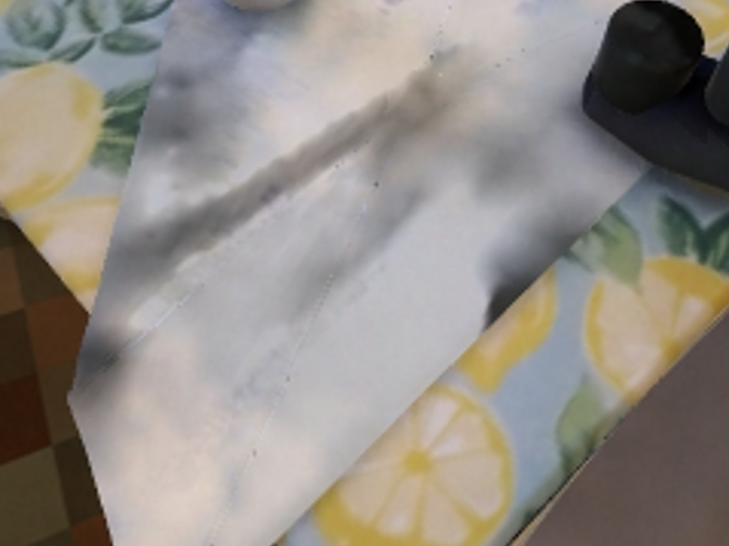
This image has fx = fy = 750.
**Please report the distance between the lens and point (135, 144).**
13.6 inches

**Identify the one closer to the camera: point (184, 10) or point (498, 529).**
point (498, 529)

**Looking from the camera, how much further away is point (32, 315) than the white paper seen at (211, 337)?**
14.3 inches

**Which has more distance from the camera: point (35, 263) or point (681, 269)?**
point (35, 263)

